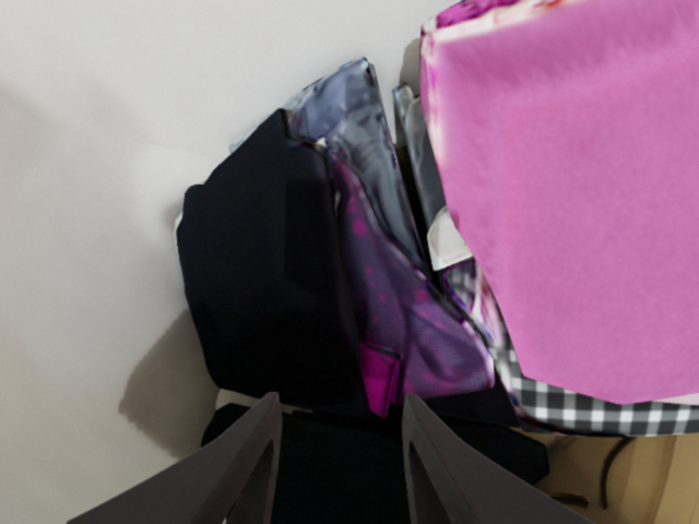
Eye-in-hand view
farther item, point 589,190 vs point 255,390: Point 255,390
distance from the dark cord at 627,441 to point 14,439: 67.6 cm
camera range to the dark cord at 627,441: 24.6 cm
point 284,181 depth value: 25.5 cm
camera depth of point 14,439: 24.1 cm
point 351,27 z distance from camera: 23.0 cm
